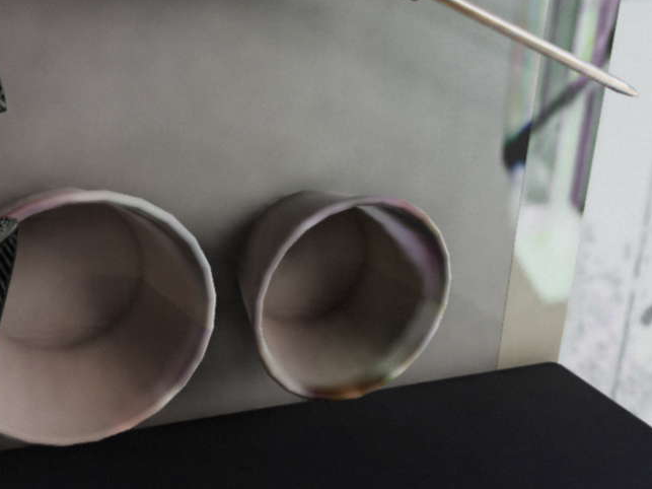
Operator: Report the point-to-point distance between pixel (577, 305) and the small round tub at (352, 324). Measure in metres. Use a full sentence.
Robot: Measured in 3D, the distance from pixel (577, 305) to the small round tub at (352, 324) is 1.66 metres.
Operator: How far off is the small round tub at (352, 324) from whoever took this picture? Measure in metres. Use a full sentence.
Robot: Looking through the camera, the small round tub at (352, 324) is about 0.35 metres away.
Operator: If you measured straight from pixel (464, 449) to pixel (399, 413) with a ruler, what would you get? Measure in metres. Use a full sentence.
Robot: The 3D distance between pixel (464, 449) and pixel (399, 413) comes to 0.03 metres.
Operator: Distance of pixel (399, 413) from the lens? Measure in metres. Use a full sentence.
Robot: The distance from the camera to pixel (399, 413) comes out to 0.37 metres.
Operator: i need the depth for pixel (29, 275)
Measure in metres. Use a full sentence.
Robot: By my estimate, pixel (29, 275) is 0.29 metres from the camera.
